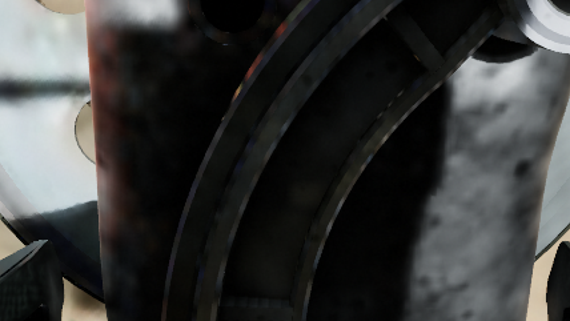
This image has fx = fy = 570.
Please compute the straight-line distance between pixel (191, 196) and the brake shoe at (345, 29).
2.8 centimetres
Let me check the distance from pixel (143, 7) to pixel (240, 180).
3.5 centimetres
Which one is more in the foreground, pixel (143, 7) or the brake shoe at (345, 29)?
The brake shoe at (345, 29)
